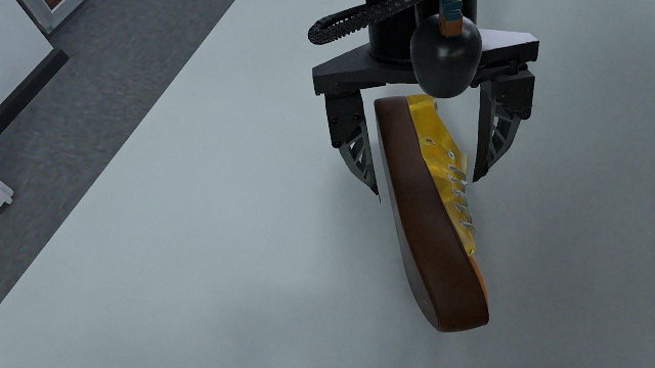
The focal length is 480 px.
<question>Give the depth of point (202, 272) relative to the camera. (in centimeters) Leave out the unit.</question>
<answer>44.2</answer>
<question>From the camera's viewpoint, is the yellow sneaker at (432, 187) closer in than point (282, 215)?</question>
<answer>Yes.</answer>
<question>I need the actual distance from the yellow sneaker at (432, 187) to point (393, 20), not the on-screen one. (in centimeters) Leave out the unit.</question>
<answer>13.3</answer>
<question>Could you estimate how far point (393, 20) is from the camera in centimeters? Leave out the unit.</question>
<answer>27.9</answer>
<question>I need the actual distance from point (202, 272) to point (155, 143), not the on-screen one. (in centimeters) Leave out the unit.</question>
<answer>18.6</answer>
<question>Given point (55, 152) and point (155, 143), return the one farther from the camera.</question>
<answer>point (55, 152)</answer>
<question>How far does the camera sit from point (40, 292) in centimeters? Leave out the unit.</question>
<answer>45.8</answer>
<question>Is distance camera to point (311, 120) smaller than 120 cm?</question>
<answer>Yes.</answer>
